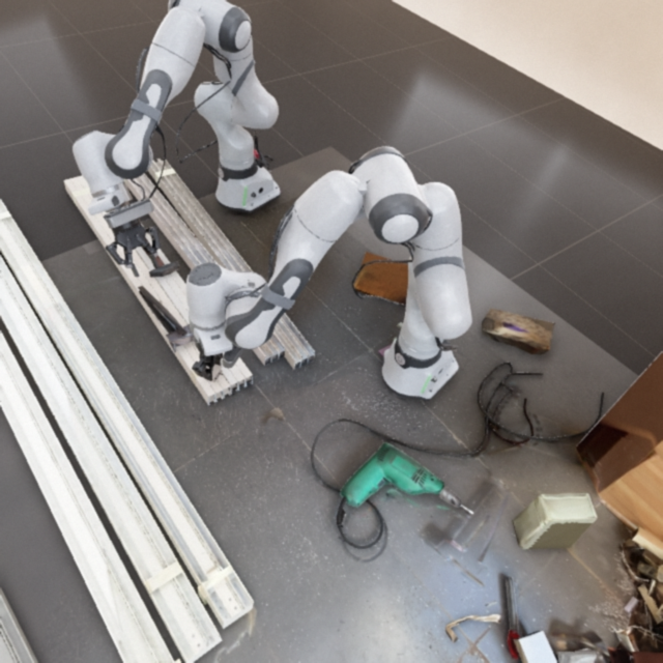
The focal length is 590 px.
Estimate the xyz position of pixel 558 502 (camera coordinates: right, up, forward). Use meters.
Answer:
(0.501, -0.377, 1.299)

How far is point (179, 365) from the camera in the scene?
1598 mm

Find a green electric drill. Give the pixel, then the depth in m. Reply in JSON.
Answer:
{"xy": [390, 458], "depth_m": 1.424}

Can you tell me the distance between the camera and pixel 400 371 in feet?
5.103

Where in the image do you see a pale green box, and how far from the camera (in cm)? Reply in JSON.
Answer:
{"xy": [571, 517], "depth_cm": 128.0}

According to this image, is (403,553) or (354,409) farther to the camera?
(354,409)

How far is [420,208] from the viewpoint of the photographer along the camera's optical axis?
1.067m

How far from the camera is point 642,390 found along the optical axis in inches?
51.63

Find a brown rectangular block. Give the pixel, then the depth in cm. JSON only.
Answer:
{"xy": [499, 325], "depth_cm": 179.2}

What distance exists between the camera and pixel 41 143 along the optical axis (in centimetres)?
214.5

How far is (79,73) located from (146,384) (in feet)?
5.409

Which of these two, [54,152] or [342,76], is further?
[342,76]

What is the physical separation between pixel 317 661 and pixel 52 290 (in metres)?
1.189

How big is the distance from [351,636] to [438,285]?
29.73 inches

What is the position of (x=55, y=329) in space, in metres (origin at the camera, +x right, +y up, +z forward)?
(-0.737, 0.004, 1.576)

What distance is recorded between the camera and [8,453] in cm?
138.0

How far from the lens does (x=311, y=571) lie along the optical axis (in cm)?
129.3

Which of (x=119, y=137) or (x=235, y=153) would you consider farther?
(x=235, y=153)

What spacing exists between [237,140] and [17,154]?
2.798 feet

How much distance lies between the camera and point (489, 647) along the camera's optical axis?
123.8cm
